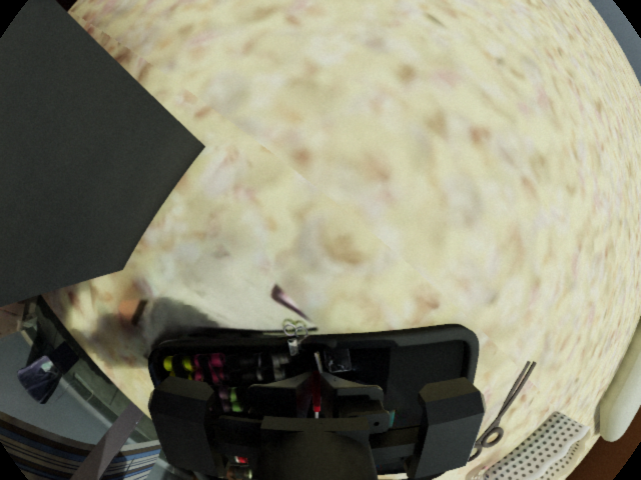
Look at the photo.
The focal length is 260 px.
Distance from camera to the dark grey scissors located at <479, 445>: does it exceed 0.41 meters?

No.

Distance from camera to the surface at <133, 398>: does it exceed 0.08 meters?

Yes.

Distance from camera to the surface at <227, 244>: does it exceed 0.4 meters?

No.

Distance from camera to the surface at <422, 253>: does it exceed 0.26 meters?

No.

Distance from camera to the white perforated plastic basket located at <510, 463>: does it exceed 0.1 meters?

Yes.

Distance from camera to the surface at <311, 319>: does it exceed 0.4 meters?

No.

